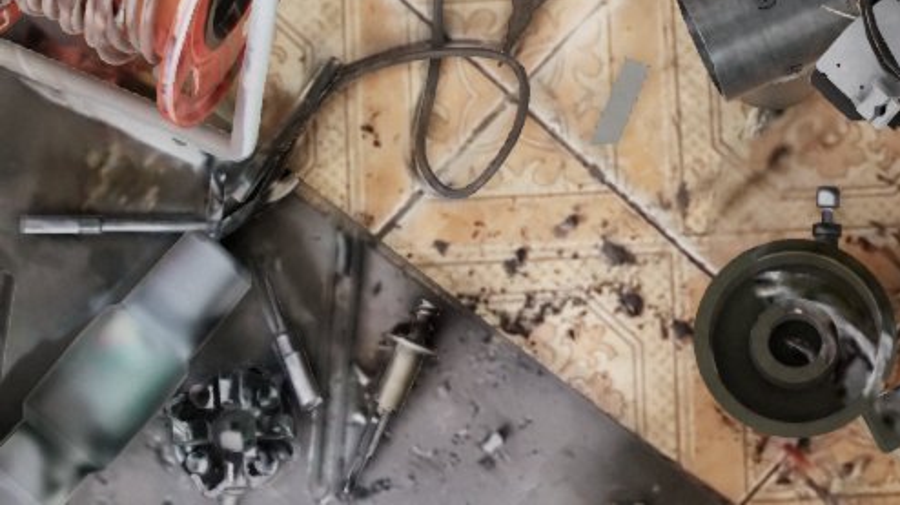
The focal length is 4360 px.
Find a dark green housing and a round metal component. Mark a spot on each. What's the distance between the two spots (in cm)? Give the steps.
Dark green housing: pixel (798, 305), depth: about 284.1 cm
Round metal component: pixel (283, 445), depth: about 290.4 cm
Offset across the image: about 35.3 cm
Depth offset = 290.4 - 284.1 = 6.3 cm
Distance = sqrt(offset across the image^2 + depth offset^2) = sqrt(35.3^2 + 6.3^2) = 35.9 cm
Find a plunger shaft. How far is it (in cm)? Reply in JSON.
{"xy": [407, 372], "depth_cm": 289.1}
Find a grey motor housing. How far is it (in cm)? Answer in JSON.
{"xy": [746, 13], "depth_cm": 278.4}
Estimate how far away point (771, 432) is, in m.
2.814
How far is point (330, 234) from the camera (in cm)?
293.7
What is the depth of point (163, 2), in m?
2.764
